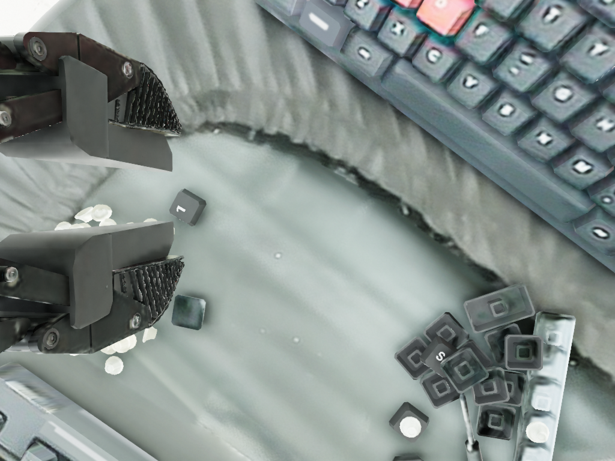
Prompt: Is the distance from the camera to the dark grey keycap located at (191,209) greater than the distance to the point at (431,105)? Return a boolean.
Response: True

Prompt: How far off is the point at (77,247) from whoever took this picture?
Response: ~12 centimeters.

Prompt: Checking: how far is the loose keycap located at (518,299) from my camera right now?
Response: ~21 centimeters.

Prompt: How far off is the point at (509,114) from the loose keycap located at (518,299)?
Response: ~10 centimeters.

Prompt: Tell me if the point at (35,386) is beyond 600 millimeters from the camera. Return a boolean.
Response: False

